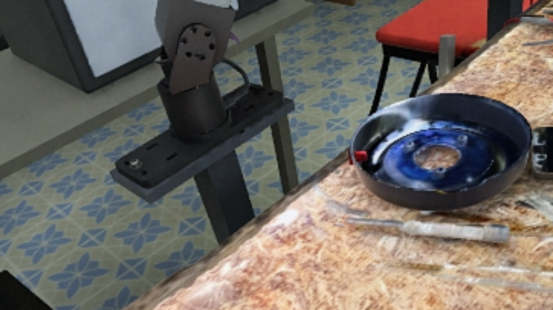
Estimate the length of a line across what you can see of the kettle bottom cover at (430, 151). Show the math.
True size ≈ 15.0 cm
Edges: (348, 151), (530, 151)
Apparent size = 530 − 348 = 182 px
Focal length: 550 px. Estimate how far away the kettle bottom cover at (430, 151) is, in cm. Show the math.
Depth = focal length × true size / apparent size = 550 × 15.0 / 182 = 45.3 cm
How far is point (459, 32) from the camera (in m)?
1.434
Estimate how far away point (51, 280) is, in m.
2.039
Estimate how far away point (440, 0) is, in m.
1.621
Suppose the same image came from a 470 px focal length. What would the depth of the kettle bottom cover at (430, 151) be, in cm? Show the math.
Depth = focal length × true size / apparent size = 470 × 15.0 / 182 = 38.7 cm
